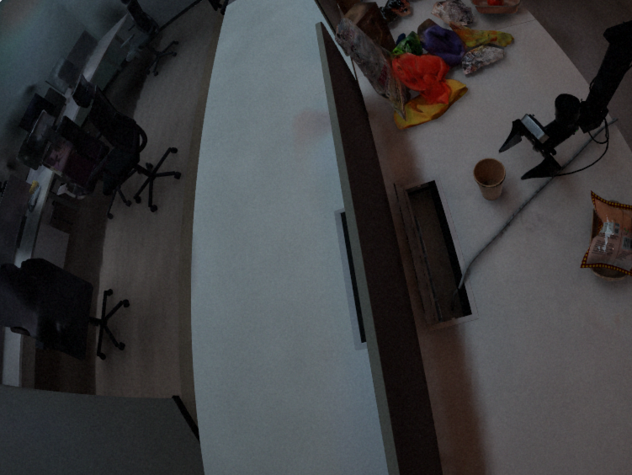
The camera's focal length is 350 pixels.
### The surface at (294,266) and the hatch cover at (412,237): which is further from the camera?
The farther one is the surface at (294,266).

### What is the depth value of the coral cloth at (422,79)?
96.8 cm.

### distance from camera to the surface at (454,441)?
Roughly 65.9 cm.

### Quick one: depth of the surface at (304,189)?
Looks like 110.8 cm.

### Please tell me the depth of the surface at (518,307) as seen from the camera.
It's roughly 69.5 cm from the lens.

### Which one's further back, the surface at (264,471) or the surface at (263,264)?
The surface at (263,264), I'd say.

